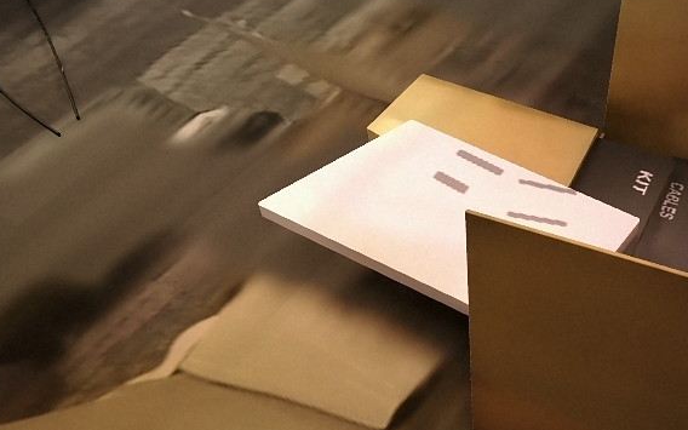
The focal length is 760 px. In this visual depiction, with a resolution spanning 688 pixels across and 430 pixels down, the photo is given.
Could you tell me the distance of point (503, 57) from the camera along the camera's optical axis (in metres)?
1.405

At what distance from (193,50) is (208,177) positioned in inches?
15.56

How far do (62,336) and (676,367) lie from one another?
84.3cm

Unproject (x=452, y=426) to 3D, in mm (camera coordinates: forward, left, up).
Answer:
(926, -132, -259)

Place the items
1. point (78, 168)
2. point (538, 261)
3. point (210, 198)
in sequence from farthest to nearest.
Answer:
point (78, 168) → point (210, 198) → point (538, 261)

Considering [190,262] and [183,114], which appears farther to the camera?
[183,114]

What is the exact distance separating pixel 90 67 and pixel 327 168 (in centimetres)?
77.4

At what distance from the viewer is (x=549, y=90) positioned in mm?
1325

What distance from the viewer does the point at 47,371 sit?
3.519 feet

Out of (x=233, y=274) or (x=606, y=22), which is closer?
(x=233, y=274)

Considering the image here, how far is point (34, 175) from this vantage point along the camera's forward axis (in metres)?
1.376

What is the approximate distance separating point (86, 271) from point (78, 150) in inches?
12.15

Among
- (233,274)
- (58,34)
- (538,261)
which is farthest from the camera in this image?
(58,34)

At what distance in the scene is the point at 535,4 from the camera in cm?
150.4

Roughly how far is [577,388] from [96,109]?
3.606ft

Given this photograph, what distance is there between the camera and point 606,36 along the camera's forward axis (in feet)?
4.599

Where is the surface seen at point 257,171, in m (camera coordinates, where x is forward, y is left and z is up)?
(1.294, 0.147, 0.074)

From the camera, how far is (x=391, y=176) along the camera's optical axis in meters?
1.027

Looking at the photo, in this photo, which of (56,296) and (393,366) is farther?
(56,296)

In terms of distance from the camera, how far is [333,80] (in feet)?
4.706

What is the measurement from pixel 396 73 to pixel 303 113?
192mm

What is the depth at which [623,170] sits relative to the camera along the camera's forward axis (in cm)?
101.9

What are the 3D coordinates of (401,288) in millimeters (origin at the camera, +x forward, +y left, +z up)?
(1080, -82, -105)
